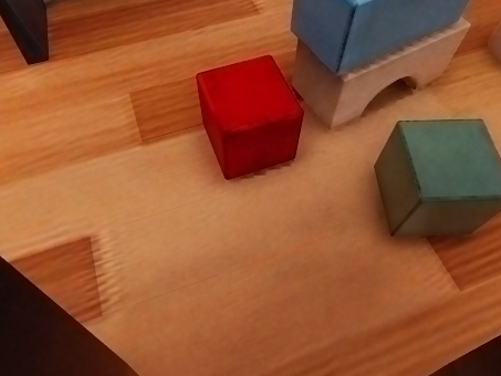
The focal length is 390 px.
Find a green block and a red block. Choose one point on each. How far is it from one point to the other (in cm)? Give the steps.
Green block: pixel (419, 184), depth ≈ 11.3 cm
Red block: pixel (263, 124), depth ≈ 12.5 cm
Gap in the image plane ≈ 4.9 cm
Depth gap = 12.5 − 11.3 = 1.2 cm
Total distance = √(gap in the image plane² + depth gap²) = √(4.9² + 1.2²) = 5.0 cm
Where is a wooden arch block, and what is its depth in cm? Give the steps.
Position in the image: (417, 65)
Opposite edges: (293, 87), (446, 66)
Size in the image = √((446 − 293)² + (87 − 66)²) = 154 px
Actual size ≈ 6.6 cm
Depth = focal length × actual size / size in the image = 390 × 6.6 / 154 = 16.7 cm
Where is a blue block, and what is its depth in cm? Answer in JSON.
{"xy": [368, 16], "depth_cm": 11.7}
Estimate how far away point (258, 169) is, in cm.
14.6
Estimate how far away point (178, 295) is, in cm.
12.4
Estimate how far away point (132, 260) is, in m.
0.13
